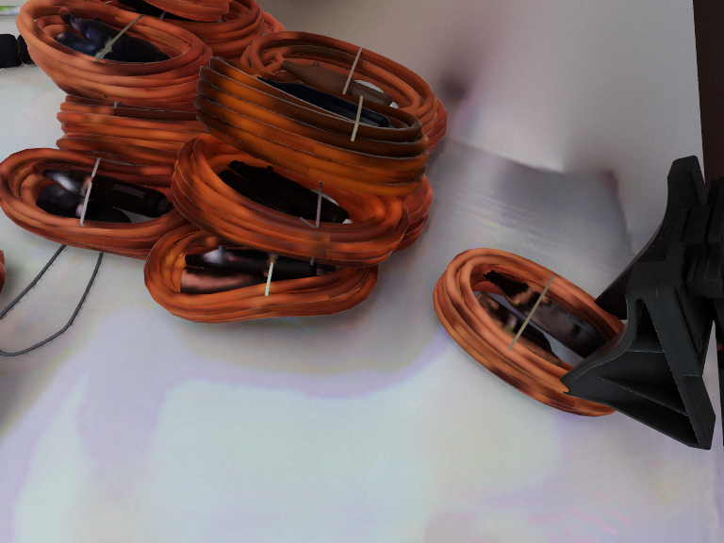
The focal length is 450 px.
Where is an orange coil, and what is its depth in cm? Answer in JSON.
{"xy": [571, 322], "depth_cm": 29.7}
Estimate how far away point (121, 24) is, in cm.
36.0
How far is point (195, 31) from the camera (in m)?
0.36
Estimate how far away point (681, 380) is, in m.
0.20
